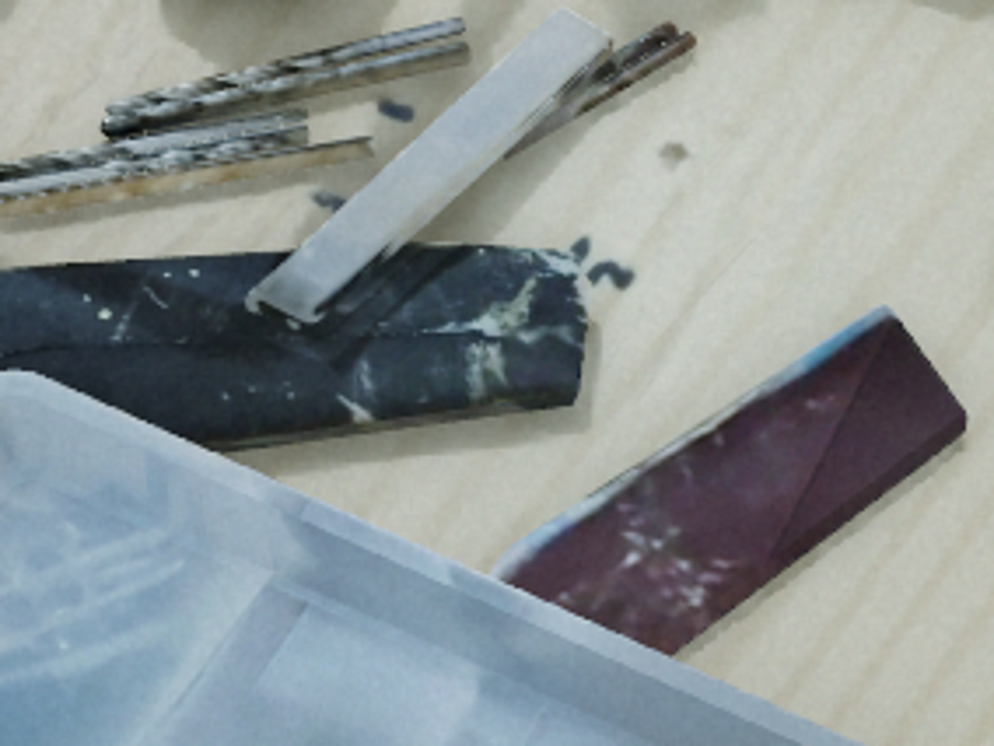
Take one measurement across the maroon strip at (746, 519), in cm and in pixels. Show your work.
Actual size ~ 3.4 cm
Edges: (687, 431), (780, 571)
Size in pixels = sqrt((780 - 687)**2 + (571 - 431)**2) = 168 px
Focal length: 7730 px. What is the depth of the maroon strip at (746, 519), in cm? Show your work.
Depth = focal length * actual size / size in pixels = 7730 * 3.4 / 168 = 156.4 cm
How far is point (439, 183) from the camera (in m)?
1.495
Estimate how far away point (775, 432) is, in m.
1.484
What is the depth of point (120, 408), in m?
1.468
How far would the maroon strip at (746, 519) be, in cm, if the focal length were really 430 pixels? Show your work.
Depth = focal length * actual size / size in pixels = 430 * 3.4 / 168 = 8.7 cm
